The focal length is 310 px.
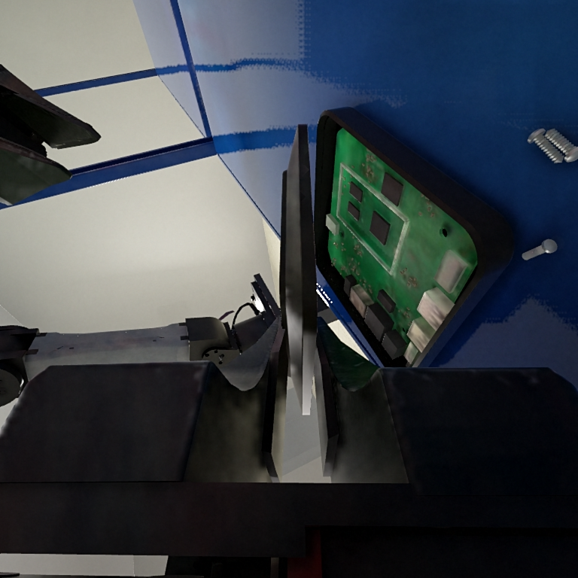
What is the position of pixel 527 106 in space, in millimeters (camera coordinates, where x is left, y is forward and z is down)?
(-64, 83, -49)

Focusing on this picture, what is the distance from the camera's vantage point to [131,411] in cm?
3.1

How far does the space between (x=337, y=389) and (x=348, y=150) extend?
0.129m

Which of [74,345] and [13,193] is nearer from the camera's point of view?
[13,193]

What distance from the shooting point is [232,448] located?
0.046 metres

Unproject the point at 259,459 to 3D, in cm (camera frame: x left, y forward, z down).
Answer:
(0.7, 7.4, 4.1)

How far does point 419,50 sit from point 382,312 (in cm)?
12.1

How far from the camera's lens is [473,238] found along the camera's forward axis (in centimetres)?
9.4

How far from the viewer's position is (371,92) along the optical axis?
0.450ft

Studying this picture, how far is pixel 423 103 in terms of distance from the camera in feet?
0.373

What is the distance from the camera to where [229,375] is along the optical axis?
0.262ft

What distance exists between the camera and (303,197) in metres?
0.109

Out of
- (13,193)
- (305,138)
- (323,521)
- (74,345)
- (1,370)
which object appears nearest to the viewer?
(323,521)

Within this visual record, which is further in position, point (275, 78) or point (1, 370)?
point (1, 370)

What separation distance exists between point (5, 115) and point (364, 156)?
1.062 feet

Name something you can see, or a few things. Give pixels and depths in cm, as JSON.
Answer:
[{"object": "small silver screw", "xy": [546, 244], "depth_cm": 8.8}, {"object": "black bottom cover", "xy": [293, 244], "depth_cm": 10.3}]

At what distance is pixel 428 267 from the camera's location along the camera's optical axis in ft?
0.434

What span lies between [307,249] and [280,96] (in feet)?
0.621
